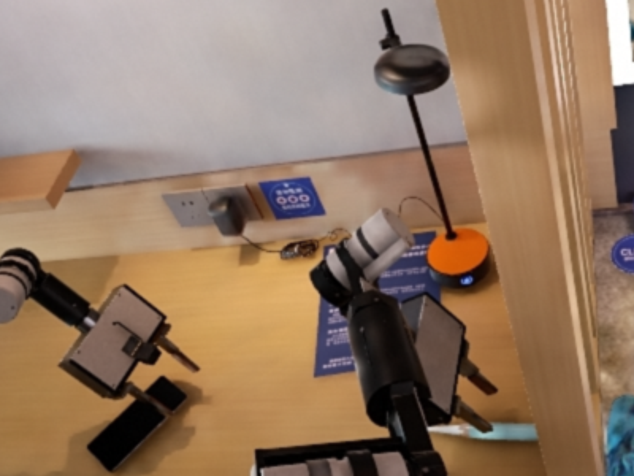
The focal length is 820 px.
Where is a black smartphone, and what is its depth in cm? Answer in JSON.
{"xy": [129, 437], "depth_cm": 129.7}
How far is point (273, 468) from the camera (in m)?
0.647
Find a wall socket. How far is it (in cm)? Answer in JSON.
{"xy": [170, 199], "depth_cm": 147.8}
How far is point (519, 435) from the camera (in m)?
1.105
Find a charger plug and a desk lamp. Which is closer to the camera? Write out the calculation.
Charger plug: pixel (233, 218), depth ≈ 142.8 cm
Desk lamp: pixel (412, 70), depth ≈ 102.0 cm
Compare the depths: 102.0 < 142.8
Closer to the camera: desk lamp
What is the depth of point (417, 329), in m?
1.006
